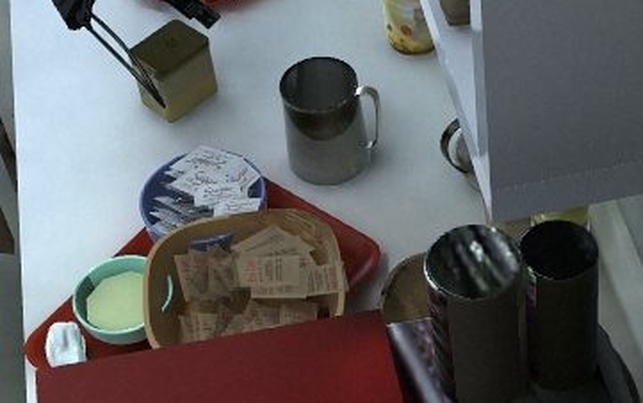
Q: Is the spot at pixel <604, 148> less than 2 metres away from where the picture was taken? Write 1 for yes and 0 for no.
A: 1
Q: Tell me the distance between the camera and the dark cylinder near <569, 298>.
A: Approximately 1.03 metres.
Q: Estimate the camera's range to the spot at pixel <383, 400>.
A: Its depth is about 1.06 metres.
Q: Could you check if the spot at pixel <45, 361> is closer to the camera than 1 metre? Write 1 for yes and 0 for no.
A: 0
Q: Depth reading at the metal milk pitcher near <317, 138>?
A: Roughly 1.87 metres.
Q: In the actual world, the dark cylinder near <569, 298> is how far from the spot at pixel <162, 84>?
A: Around 1.03 metres.
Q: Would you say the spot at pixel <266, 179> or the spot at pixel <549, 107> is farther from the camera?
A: The more distant is the spot at pixel <266, 179>.
